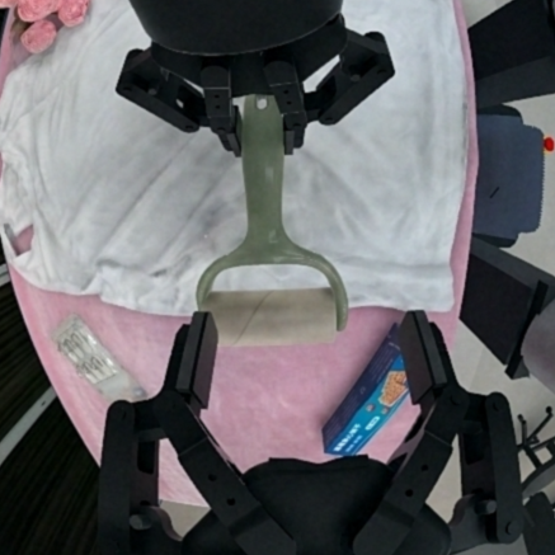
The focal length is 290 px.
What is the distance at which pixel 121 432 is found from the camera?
0.08 meters

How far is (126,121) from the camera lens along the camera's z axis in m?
0.26

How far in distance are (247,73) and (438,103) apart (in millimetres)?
244

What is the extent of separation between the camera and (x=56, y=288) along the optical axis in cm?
33.7

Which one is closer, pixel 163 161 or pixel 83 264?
pixel 163 161

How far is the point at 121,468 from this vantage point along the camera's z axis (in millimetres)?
73

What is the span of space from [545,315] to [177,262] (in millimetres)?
509

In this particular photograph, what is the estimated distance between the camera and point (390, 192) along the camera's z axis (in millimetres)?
281

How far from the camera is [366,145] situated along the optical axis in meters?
0.27

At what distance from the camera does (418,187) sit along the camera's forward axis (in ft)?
0.90

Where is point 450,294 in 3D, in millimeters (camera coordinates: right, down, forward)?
(193, 20, 290)

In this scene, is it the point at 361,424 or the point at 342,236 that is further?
the point at 361,424

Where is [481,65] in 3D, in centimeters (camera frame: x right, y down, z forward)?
(39.9, -41.3, 36.6)

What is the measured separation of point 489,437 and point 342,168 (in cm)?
26.2

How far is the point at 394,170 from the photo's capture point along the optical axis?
27.5 centimetres

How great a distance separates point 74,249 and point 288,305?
0.966ft
